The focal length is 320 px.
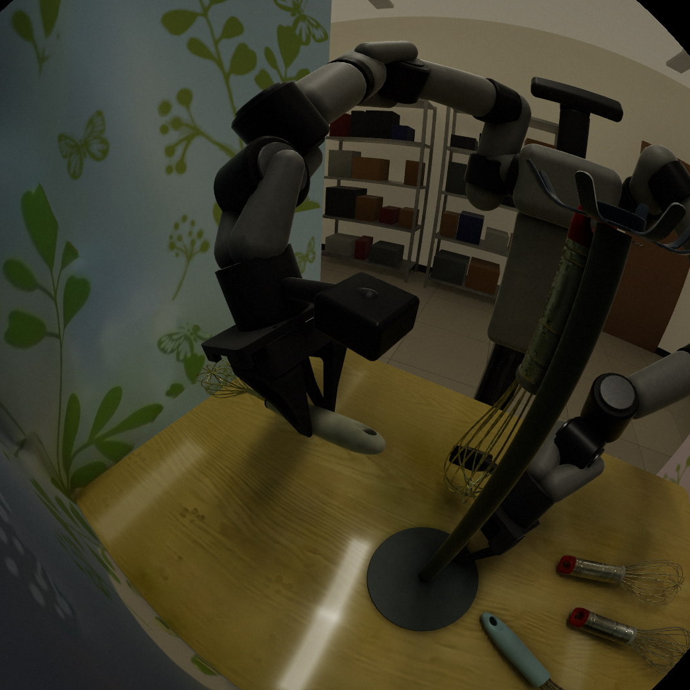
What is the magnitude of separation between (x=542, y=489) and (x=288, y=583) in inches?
11.69

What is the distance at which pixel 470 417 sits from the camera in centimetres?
55.9

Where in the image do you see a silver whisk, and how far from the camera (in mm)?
(577, 246), 126 mm

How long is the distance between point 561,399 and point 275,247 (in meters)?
0.19

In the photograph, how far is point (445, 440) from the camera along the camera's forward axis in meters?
0.51

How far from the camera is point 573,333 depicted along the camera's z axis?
126 millimetres

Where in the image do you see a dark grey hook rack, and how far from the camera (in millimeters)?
(445,589), 294 millimeters

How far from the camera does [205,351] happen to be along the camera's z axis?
0.715ft

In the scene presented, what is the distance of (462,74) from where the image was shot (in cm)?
36.7

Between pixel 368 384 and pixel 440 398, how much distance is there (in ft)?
0.47

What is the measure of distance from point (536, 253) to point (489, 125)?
254 millimetres

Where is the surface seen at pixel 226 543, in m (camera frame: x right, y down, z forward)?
(-0.143, 0.246, 0.329)

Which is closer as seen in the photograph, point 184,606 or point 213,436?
point 184,606

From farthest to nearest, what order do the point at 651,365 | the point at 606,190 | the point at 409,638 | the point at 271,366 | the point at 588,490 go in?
1. the point at 588,490
2. the point at 606,190
3. the point at 651,365
4. the point at 409,638
5. the point at 271,366

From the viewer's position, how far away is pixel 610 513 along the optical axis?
36.4cm

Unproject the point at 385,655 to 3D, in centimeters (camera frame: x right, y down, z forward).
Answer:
(5.0, 32.8, 22.9)

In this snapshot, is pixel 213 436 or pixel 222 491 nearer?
pixel 222 491

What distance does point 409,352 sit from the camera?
208.0 centimetres

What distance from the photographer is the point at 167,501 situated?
0.36m
